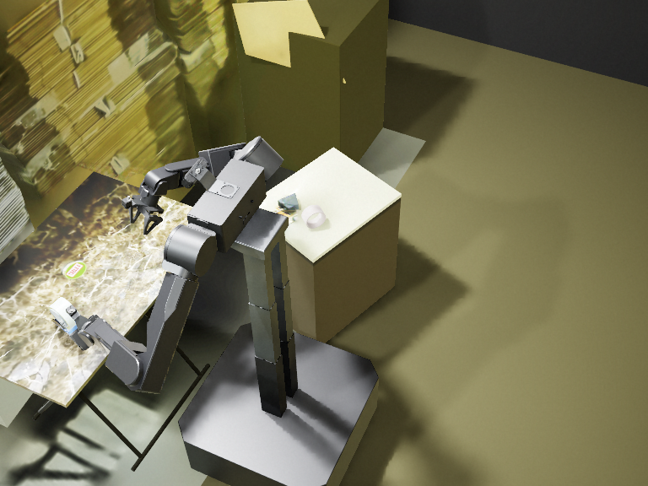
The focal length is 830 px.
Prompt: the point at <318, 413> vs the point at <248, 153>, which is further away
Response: The point at <318, 413>.

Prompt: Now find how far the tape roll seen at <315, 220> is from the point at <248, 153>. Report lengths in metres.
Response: 0.83 metres.

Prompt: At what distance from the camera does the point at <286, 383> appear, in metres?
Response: 3.07 metres.

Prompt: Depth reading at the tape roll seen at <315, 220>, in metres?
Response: 3.26 metres.

